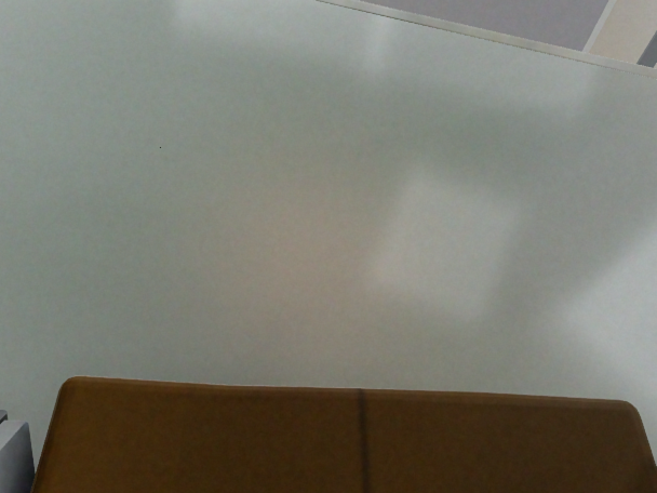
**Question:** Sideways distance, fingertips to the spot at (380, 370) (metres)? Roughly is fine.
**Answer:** right 0.01m

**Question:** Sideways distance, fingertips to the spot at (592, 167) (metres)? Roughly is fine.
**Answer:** right 0.09m

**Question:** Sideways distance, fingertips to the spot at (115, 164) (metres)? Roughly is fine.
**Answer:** left 0.07m

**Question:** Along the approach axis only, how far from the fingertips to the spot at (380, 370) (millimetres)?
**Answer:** 65mm

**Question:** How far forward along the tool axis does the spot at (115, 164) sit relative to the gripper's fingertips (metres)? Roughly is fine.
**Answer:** 0.11m

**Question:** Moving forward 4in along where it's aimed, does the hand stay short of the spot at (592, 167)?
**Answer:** yep

